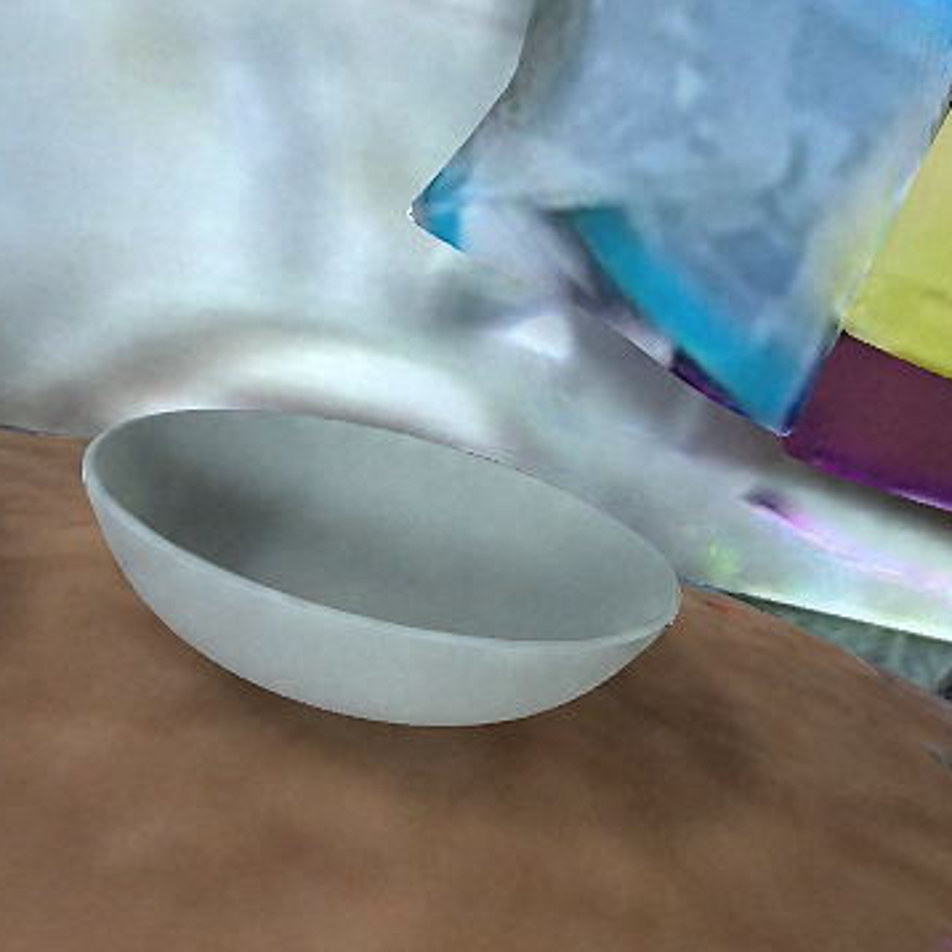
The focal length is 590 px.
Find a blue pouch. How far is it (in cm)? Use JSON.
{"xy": [676, 155], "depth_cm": 18.0}
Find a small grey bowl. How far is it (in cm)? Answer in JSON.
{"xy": [307, 519], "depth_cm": 18.4}
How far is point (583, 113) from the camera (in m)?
0.18
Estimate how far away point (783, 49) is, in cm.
17.0
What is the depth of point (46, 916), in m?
0.07
